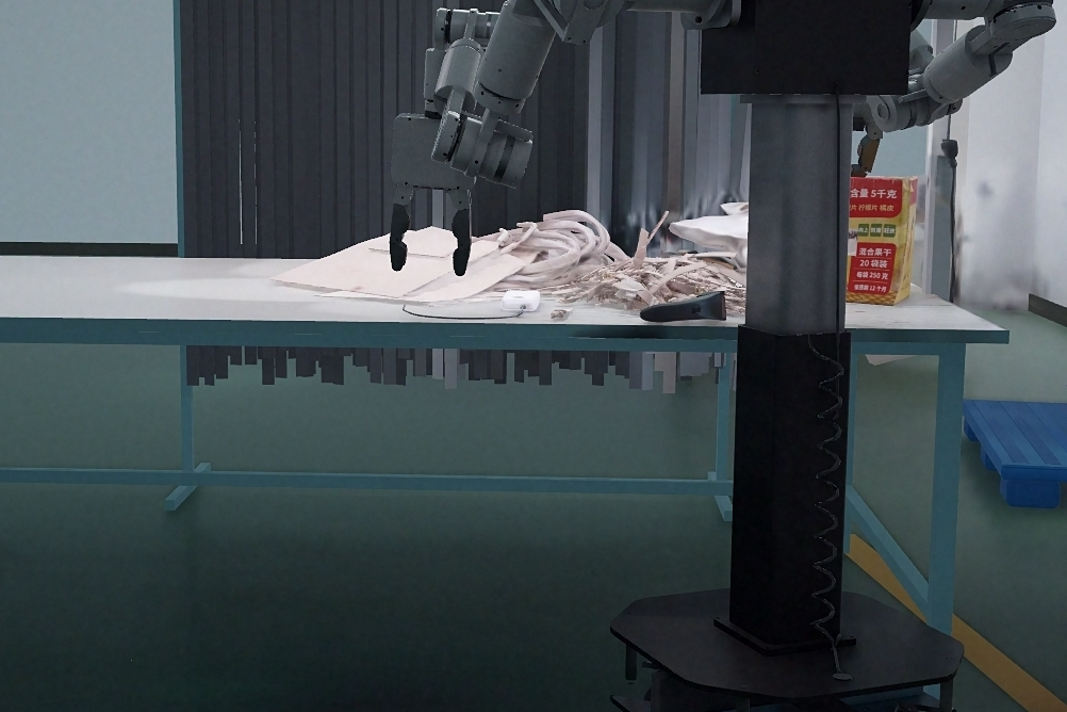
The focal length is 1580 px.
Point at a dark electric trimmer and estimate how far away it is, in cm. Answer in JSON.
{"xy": [711, 305], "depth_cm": 298.5}
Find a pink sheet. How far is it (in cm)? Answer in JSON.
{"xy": [377, 275], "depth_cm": 345.9}
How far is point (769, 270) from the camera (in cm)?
253.9
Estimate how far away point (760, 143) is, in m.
2.546
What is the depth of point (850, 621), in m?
2.730
